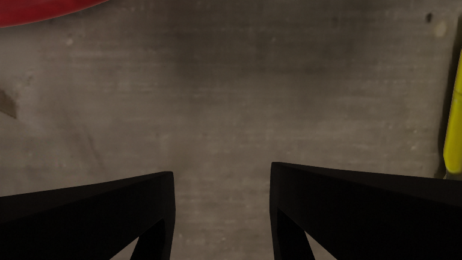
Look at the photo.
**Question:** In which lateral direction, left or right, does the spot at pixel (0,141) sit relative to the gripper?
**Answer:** left

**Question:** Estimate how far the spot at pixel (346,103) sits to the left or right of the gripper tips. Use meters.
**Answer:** right 0.053 m

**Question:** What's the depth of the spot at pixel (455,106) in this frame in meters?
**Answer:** about 0.143 m

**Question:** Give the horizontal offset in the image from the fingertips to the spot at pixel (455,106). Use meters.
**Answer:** right 0.094 m

